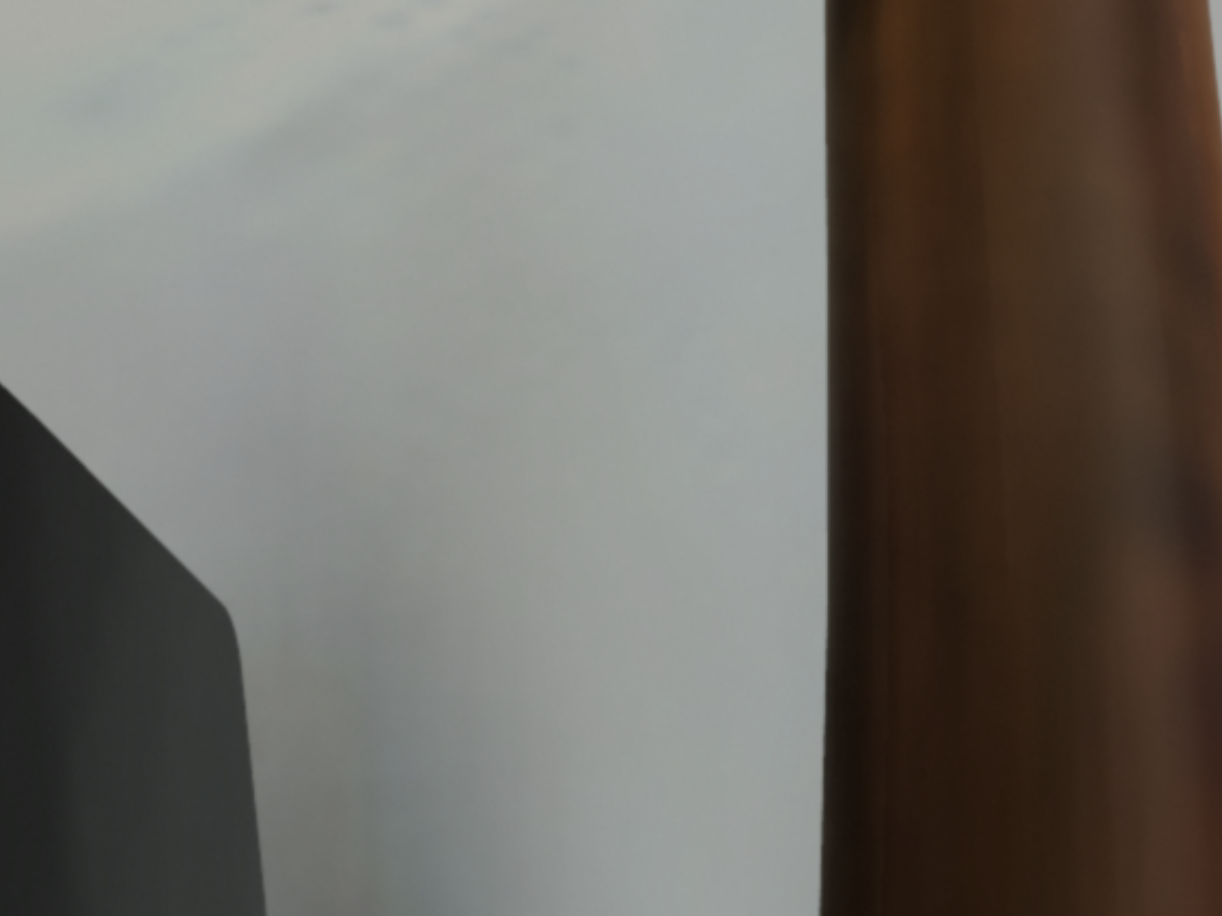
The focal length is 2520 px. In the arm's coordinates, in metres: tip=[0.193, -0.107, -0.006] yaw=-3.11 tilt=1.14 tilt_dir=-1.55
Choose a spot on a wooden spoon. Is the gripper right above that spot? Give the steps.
Wooden spoon: pixel (998, 1)
Going straight down, the gripper lands at: (1149, 861)
Offset right in the picture ≈ -0.004 m
Offset up in the picture ≈ 0.020 m
Picture right, in the arm's axes = (cos(yaw), sin(yaw)) = (cos(-3.11), sin(-3.11)) = (-1.000, -0.032)
Picture up, in the arm's axes = (-sin(yaw), cos(yaw)) = (0.032, -1.000)
Move = offset right × picture right + offset up × picture up = -0.004 × (-1.000, -0.032) + 0.020 × (0.032, -1.000) = (0.005, -0.020) m
New position = tip + move = (0.193, -0.107) + (0.005, -0.020) = (0.198, -0.127) m
Distance to move = √(0.005² + (-0.020)²) = 0.021 m
Lined up (within 0.02 m)? 0.021 ≥ 0.02, so no
